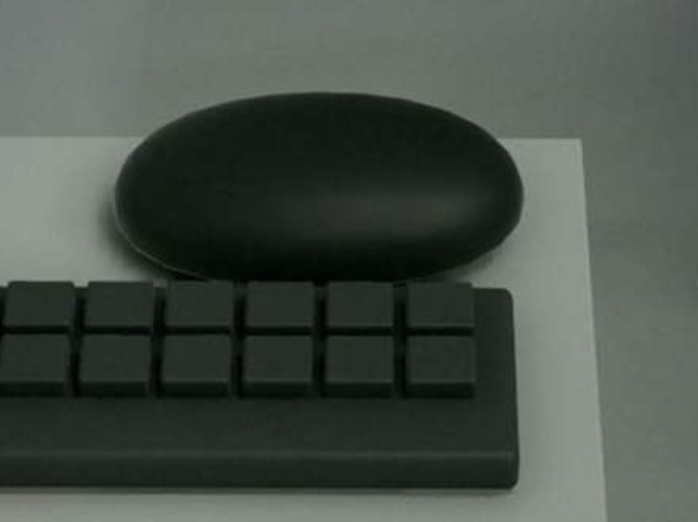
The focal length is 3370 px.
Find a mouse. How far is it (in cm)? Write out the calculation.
Position in the image: (237, 215)
Opposite edges: (114, 189), (524, 189)
Span in pixels = 524 - 114 = 410 px
Actual span ≈ 10.1 cm
Distance from the camera = focal length × actual span / span in pixels = 3370 × 10.1 / 410 = 83.0 cm
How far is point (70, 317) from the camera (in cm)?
79.4
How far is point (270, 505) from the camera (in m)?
0.774
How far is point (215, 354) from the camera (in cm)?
78.5
